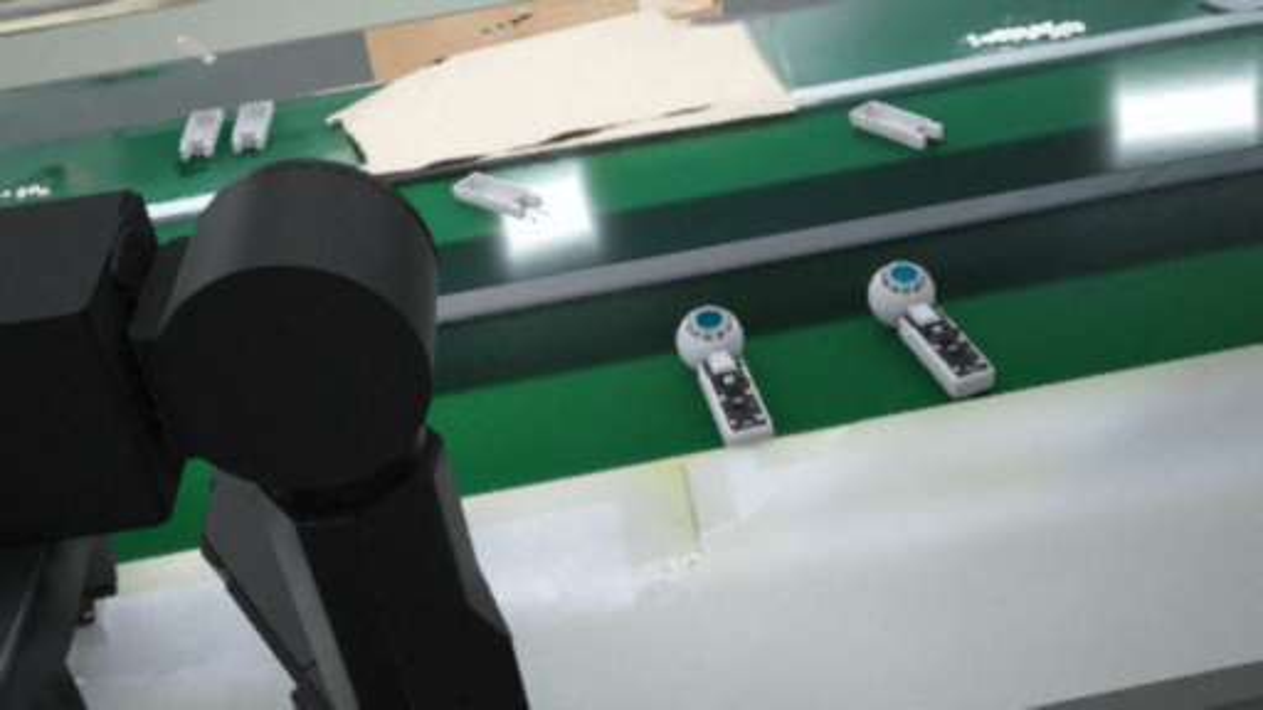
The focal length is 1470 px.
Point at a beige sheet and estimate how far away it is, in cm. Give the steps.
Position in the image: (615, 67)
Opposite edges: (328, 124), (776, 50)
Apparent size = sqrt((776 - 328)**2 + (124 - 50)**2) = 454 px
Actual size ~ 62.6 cm
Depth = focal length * actual size / apparent size = 1470 * 62.6 / 454 = 202.7 cm
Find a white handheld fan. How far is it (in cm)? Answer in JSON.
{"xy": [946, 351], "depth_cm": 140.0}
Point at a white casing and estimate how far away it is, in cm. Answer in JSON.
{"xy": [504, 193], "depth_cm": 181.0}
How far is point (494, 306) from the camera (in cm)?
161.1
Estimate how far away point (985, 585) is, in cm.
117.1
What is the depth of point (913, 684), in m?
1.10
